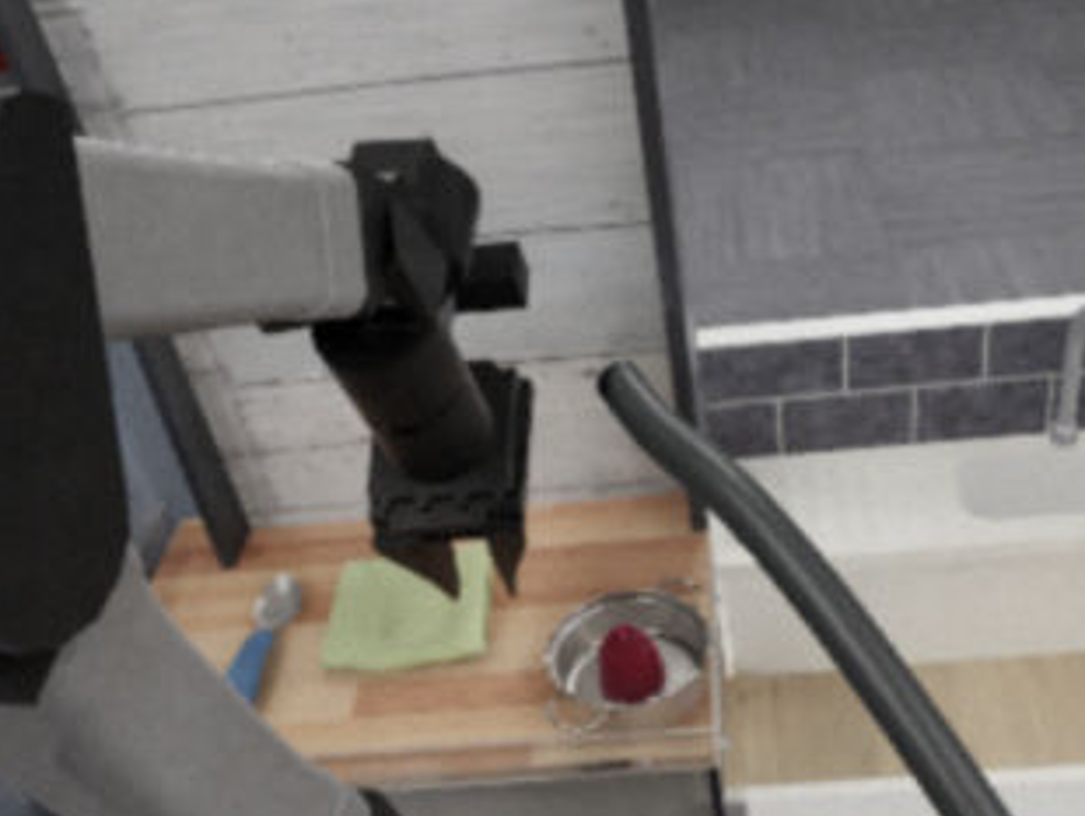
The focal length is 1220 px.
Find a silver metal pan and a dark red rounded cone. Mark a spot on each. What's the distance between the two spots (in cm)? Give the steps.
Silver metal pan: pixel (673, 625), depth ≈ 76.3 cm
Dark red rounded cone: pixel (624, 677), depth ≈ 71.6 cm
Offset in the image plane ≈ 4.0 cm
Depth offset = 76.3 − 71.6 = 4.7 cm
Total distance = √(offset in the image plane² + depth offset²) = √(4.0² + 4.7²) = 6.2 cm
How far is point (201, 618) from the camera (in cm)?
83.2
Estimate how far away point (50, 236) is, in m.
0.276
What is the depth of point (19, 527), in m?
0.268
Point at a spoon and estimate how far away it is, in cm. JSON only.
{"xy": [285, 590], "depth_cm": 83.7}
